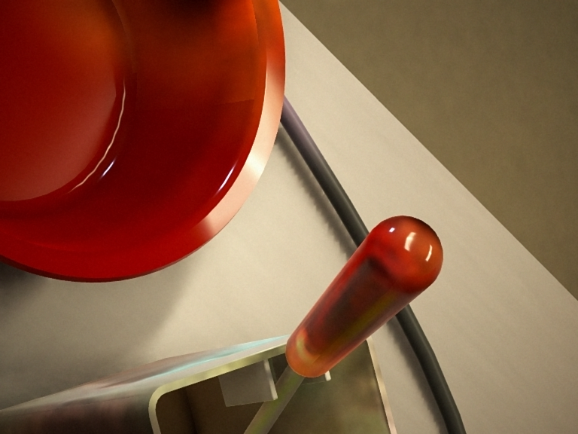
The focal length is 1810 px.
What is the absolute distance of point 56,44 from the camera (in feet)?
1.97

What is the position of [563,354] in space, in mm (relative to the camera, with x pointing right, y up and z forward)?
(110, -55, 726)

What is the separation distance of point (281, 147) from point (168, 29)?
7.1cm

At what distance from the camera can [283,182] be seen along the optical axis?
2.140 ft

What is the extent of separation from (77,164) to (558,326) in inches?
8.99

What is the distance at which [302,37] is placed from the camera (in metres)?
0.67

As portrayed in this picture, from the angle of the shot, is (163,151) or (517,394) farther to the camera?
(517,394)

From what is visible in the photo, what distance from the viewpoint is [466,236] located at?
704 mm

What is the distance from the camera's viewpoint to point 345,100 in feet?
2.22

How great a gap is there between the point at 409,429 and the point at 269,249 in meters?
0.09

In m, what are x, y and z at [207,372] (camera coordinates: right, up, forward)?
(-0.022, -0.043, 0.496)

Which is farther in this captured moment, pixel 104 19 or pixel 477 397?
pixel 477 397

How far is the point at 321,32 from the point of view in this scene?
6.260ft

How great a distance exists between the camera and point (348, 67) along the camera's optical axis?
1.92 metres

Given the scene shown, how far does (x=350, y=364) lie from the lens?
541 millimetres

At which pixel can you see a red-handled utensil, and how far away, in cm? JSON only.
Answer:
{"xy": [345, 316], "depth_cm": 45.6}

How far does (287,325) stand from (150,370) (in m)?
0.09

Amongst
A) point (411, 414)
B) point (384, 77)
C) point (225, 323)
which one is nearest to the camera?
point (225, 323)
